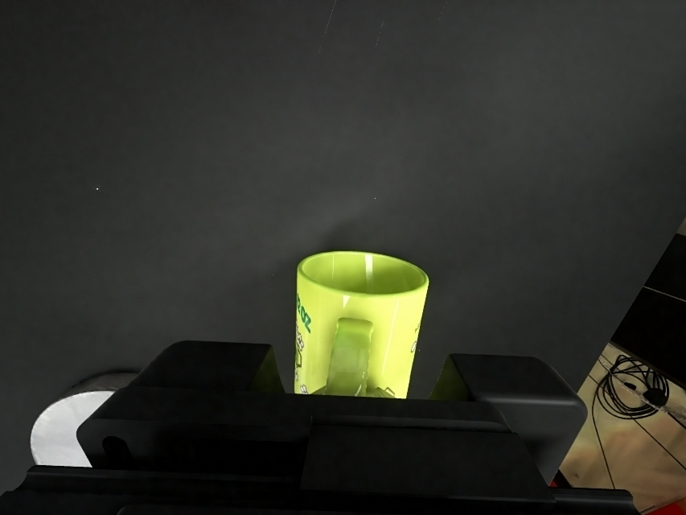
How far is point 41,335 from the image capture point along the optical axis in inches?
9.34

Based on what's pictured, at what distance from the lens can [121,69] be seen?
0.589 feet

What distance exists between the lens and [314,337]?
0.146m

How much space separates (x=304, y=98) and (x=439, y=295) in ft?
0.618

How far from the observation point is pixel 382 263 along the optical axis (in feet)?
0.665

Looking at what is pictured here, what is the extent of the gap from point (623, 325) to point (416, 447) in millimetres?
461

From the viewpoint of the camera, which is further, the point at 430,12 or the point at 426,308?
the point at 426,308

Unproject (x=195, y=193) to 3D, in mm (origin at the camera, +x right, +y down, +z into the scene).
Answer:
(-109, -48, 200)

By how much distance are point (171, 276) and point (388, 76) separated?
227mm

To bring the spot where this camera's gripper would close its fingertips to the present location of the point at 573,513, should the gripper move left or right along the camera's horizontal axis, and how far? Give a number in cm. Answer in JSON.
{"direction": "right", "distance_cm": 2.2}

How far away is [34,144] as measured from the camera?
0.194m

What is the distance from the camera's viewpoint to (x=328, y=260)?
0.198m

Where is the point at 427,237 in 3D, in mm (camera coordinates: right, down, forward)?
(72, -16, 204)

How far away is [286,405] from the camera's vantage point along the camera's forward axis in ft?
0.119

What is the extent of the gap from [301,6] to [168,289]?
0.230m

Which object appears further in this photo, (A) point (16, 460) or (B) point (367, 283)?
(A) point (16, 460)

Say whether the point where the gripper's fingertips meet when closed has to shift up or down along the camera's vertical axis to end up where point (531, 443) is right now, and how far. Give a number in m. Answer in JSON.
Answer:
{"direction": "up", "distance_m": 0.047}

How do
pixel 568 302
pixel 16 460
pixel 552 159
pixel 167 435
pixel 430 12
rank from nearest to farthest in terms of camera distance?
pixel 167 435
pixel 430 12
pixel 552 159
pixel 568 302
pixel 16 460

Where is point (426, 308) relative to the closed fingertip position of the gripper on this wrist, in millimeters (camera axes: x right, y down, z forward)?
(71, -33, 75)

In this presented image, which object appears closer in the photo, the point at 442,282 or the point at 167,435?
the point at 167,435

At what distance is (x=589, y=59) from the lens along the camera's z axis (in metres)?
0.166

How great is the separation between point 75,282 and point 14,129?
0.113 m

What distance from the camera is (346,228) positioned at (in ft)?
0.670

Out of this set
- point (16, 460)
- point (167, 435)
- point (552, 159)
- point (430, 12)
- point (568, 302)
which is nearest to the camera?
point (167, 435)

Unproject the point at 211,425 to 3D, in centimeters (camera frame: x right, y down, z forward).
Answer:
(-1.7, 2.2, 3.4)

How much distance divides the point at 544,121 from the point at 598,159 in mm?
57

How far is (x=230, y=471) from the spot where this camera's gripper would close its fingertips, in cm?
11.7
